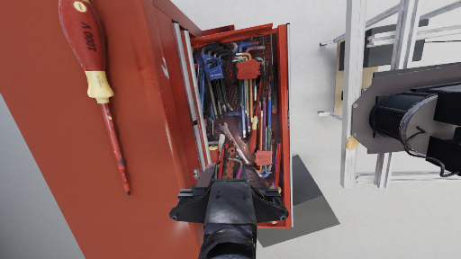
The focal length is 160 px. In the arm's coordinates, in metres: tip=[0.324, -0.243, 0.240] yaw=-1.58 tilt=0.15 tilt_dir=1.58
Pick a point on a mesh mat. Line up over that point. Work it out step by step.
Mesh mat: at (235, 121)
Going straight down, the gripper lands at: (242, 126)
Error right in the picture ≈ -0.019 m
Error up in the picture ≈ 0.009 m
Picture right, in the arm's axes = (cos(yaw), sin(yaw)) = (cos(-1.58), sin(-1.58)) = (-0.009, -1.000)
Picture up, in the arm's axes = (-sin(yaw), cos(yaw)) = (1.000, -0.009)
Move = error right × picture right + error up × picture up = -0.019 × (-0.009, -1.000) + 0.009 × (1.000, -0.009) = (0.009, 0.019) m
New position = tip + move = (0.324, -0.243) + (0.009, 0.019) = (0.333, -0.224) m
Length of the move = √(0.009² + 0.019²) = 0.021 m
Lined up before the move (within 0.02 m)? 0.021 ≥ 0.02, so no
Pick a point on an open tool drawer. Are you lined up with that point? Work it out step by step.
Open tool drawer: at (282, 57)
Going straight down, the gripper lands at: (242, 126)
Error right in the picture ≈ 0.080 m
Error up in the picture ≈ 0.156 m
Picture right, in the arm's axes = (cos(yaw), sin(yaw)) = (cos(-1.58), sin(-1.58)) = (-0.009, -1.000)
Picture up, in the arm's axes = (-sin(yaw), cos(yaw)) = (1.000, -0.009)
Move = error right × picture right + error up × picture up = 0.080 × (-0.009, -1.000) + 0.156 × (1.000, -0.009) = (0.155, -0.081) m
New position = tip + move = (0.324, -0.243) + (0.155, -0.081) = (0.479, -0.324) m
Length of the move = √(0.155² + (-0.081)²) = 0.175 m
Lined up (within 0.02 m)? 0.175 ≥ 0.02, so no
